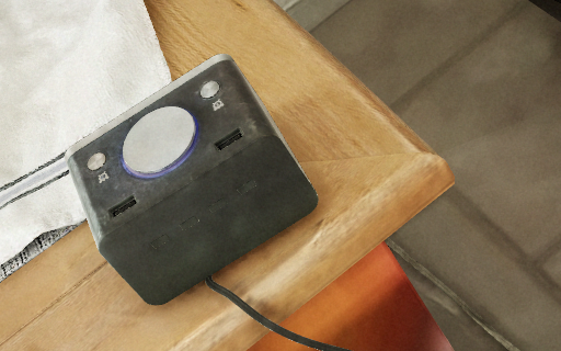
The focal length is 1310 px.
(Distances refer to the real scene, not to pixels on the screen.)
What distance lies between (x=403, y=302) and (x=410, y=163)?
135 millimetres

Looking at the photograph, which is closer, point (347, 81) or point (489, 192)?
point (347, 81)

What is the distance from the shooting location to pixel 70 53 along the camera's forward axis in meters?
0.789

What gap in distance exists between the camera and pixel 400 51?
160.8 centimetres

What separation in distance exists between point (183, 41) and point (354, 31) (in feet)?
2.999

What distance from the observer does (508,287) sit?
1.332m

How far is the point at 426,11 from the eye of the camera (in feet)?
5.352

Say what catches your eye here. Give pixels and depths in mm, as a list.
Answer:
- black power cable (268, 325): 627 mm
- black alarm clock (174, 184): 601 mm

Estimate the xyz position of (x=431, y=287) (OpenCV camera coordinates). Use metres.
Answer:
(0.158, 0.118, 1.373)

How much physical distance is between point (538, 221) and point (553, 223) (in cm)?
1.7

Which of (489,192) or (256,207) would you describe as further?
(489,192)

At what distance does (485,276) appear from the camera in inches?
53.22

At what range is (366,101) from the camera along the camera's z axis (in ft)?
2.220

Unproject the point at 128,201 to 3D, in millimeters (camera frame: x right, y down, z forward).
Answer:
(-71, 12, 610)

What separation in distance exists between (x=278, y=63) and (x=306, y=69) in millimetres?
20

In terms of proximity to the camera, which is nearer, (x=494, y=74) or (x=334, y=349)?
(x=334, y=349)

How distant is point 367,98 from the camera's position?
2.227 feet

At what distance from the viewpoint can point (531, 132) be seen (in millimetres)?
1443
